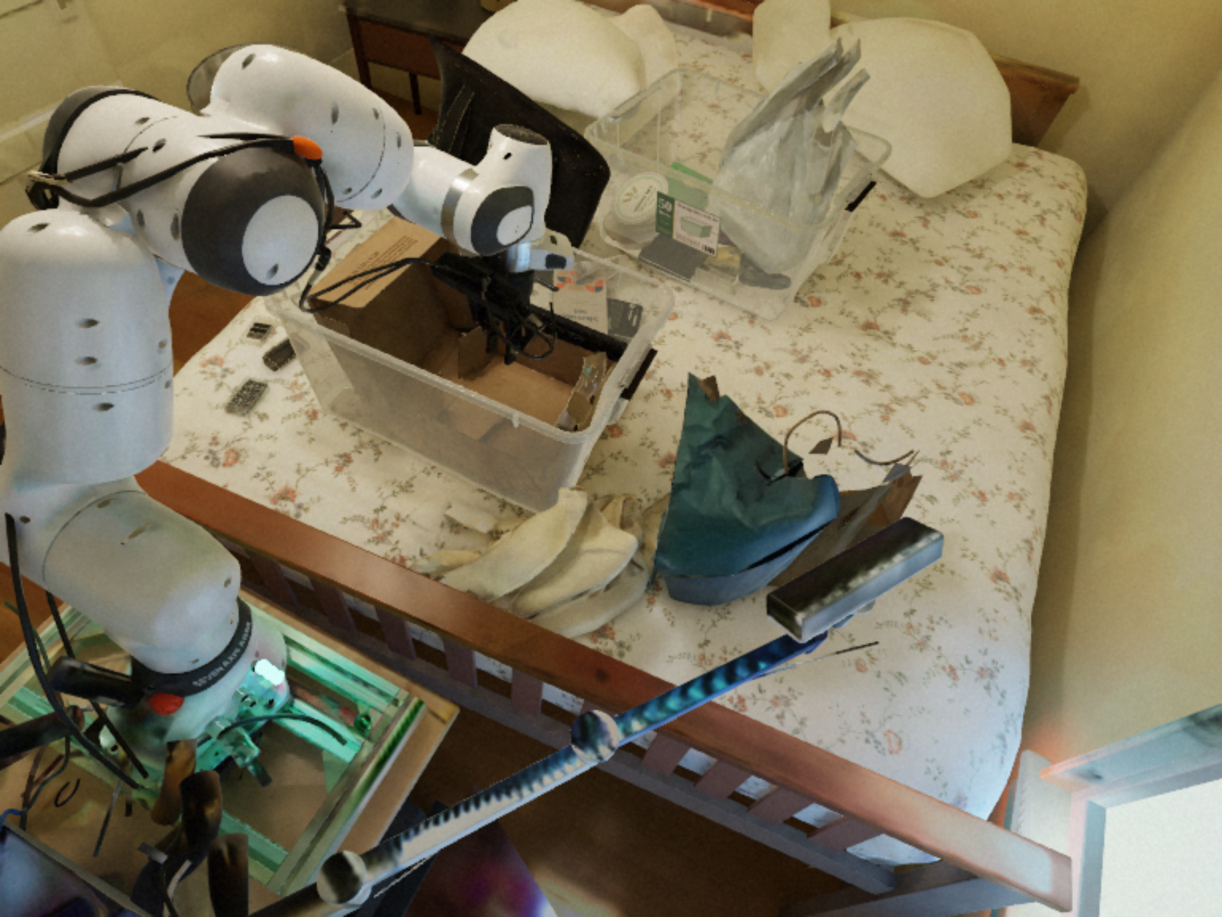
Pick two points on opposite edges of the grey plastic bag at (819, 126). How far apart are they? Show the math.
Actual size ≈ 23.1 cm
Edges: (760, 100), (859, 145)
Size in pixels = √((859 - 760)² + (145 - 100)²) = 109 px
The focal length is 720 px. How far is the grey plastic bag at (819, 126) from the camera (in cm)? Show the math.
Depth = focal length · actual size / size in pixels = 720 · 23.1 / 109 = 152.6 cm
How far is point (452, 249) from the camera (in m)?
1.286
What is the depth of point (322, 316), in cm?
108.9
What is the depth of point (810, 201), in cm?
148.6
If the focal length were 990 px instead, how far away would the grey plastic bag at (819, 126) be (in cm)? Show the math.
Depth = focal length · actual size / size in pixels = 990 · 23.1 / 109 = 209.8 cm
